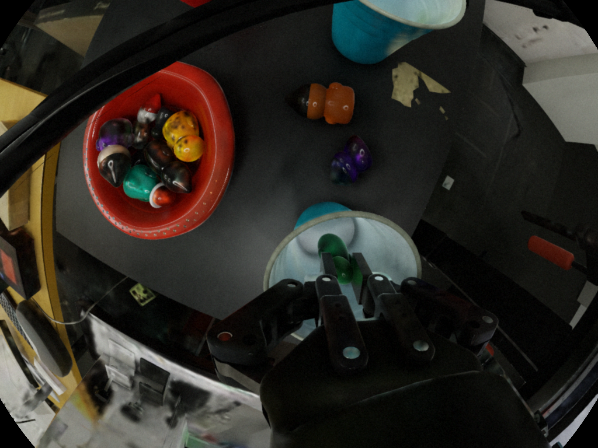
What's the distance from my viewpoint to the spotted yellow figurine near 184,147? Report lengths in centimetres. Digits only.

18

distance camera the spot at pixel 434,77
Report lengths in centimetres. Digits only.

20

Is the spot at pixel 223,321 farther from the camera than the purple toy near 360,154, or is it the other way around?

purple toy near 360,154

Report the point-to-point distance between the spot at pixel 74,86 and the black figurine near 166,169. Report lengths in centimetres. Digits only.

19

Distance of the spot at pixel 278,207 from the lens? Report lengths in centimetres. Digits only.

24

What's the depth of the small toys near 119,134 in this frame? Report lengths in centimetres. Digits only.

17

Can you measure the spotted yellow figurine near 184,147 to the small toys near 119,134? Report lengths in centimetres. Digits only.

7

